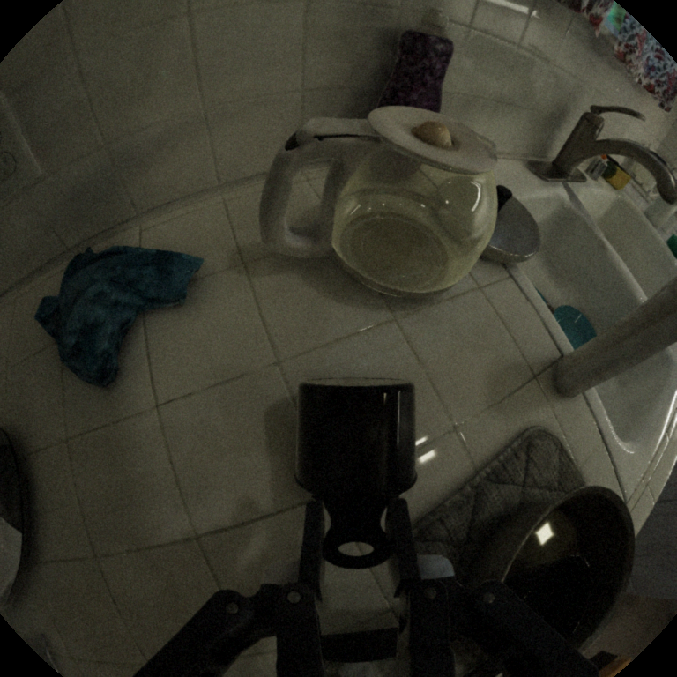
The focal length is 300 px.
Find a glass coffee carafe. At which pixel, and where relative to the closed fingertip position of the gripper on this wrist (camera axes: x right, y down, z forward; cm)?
(395, 211), offset (3.0, -15.7, 7.4)

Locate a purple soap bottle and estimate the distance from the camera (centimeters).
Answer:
(425, 78), 22.6 centimeters

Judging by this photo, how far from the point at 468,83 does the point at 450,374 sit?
0.416 metres

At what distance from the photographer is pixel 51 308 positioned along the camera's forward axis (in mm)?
200

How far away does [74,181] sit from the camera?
20.9cm

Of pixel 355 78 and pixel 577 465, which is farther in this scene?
pixel 355 78

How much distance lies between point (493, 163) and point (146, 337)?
322mm

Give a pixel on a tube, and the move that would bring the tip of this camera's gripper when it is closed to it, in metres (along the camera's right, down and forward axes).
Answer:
(656, 312), offset (0.231, -0.092, 0.023)

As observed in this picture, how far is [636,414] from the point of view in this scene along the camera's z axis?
0.298m

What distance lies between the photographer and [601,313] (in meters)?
0.488

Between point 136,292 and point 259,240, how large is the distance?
13.8cm

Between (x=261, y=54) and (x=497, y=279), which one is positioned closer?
(x=261, y=54)

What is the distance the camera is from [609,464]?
217 millimetres

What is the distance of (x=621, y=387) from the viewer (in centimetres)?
43.2

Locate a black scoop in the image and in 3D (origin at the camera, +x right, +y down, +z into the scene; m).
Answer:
[331,441], at (-0.003, 0.052, 0.145)

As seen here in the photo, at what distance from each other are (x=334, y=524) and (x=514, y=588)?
164mm

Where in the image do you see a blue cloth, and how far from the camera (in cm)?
(85, 299), 20.2 cm

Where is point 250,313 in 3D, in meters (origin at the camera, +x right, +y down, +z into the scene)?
(-0.078, -0.022, 0.260)

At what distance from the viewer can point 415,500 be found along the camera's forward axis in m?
0.203

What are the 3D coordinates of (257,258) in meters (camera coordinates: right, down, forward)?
(-0.081, -0.080, 0.288)

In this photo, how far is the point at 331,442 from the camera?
14.5 cm
